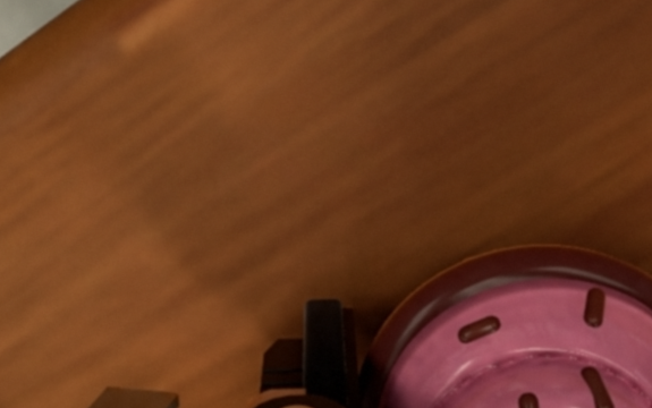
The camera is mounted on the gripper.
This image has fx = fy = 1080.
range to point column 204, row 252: 0.176 metres
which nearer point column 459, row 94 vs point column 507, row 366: Point column 507, row 366
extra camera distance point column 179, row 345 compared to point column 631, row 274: 0.034 metres
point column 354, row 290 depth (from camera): 0.178 metres
